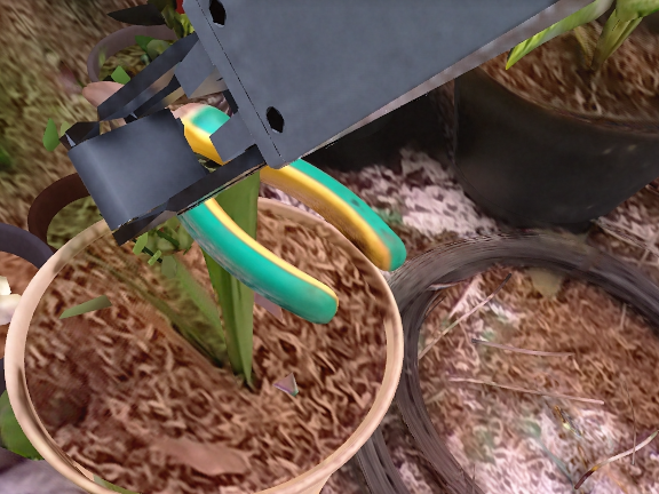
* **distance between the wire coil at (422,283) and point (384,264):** 12.0 inches
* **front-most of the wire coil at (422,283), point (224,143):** point (224,143)
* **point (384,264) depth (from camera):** 8.5 inches
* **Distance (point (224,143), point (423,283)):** 15.3 inches
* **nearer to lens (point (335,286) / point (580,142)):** point (335,286)
